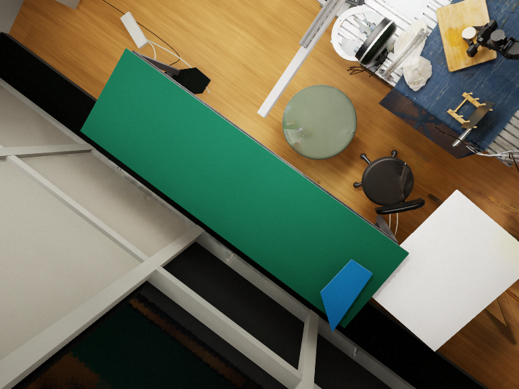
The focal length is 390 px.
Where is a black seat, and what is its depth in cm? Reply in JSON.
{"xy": [386, 173], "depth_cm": 250.6}
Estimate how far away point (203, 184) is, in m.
2.440
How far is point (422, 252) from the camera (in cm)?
228.4
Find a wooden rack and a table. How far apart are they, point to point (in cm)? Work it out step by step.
Wooden rack: pixel (457, 117), depth ≈ 210.1 cm
Table: pixel (422, 290), depth ≈ 231.8 cm
Gap across the image ≈ 99.1 cm
Depth gap = 231.8 - 210.1 = 21.7 cm
Straight-line distance = √(gap across the image² + depth gap²) = √(99.1² + 21.7²) = 101.4 cm
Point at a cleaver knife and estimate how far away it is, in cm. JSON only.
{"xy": [474, 120], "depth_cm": 204.6}
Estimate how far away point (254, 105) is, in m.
3.039
